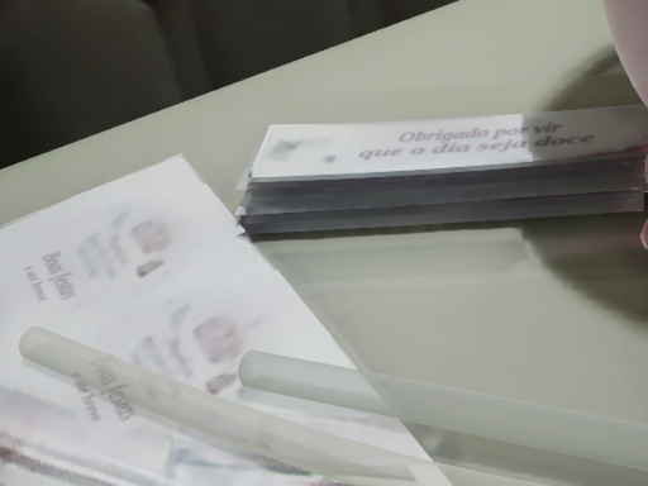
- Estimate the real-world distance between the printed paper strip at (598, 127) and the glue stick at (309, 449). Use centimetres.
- 10.3 cm
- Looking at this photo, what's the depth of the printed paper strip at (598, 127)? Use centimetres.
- 24.0 cm
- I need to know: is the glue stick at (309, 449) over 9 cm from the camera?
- Yes
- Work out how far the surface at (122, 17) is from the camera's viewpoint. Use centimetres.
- 48.2 cm
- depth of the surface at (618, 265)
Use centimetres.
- 22.7 cm
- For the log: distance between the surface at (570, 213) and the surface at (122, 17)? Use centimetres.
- 29.5 cm
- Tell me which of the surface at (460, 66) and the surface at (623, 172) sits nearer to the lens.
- The surface at (623, 172)
